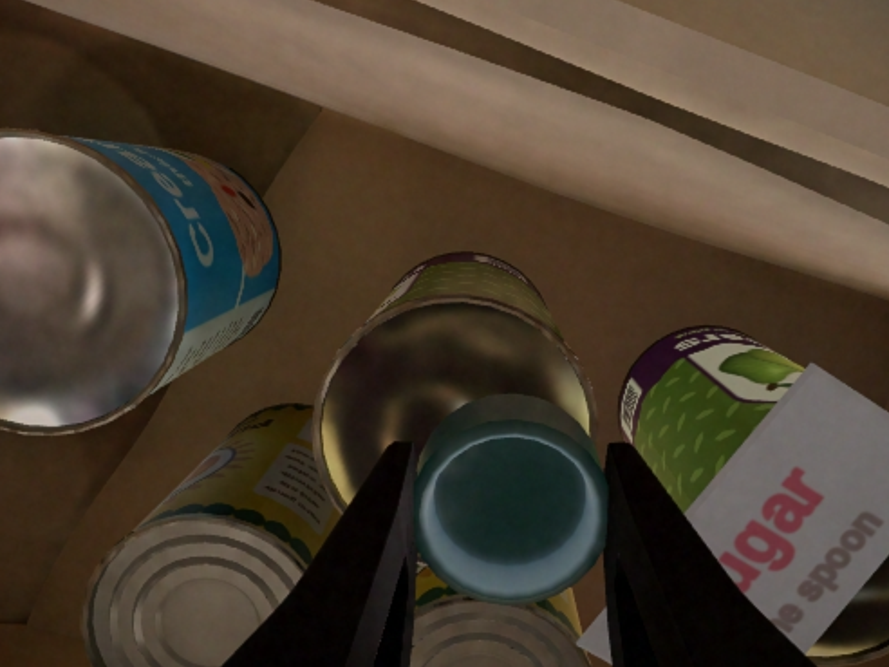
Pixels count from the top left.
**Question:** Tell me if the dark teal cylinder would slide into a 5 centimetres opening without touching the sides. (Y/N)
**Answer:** Y

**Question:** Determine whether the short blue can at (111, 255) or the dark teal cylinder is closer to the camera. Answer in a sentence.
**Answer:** Comparing how far the short blue can at (111, 255) and the dark teal cylinder are from the camera, the nearer is the dark teal cylinder.

